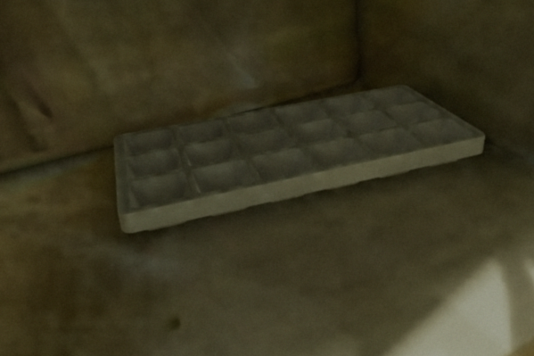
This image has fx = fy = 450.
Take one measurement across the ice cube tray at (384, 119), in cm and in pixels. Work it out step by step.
True span ≈ 25.1 cm
Edge pixels: (116, 185), (468, 123)
Apparent span = sqrt((468 - 116)^2 + (185 - 123)^2) = 357 px
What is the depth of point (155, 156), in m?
0.322
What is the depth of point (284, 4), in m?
0.405
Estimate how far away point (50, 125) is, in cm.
35.2
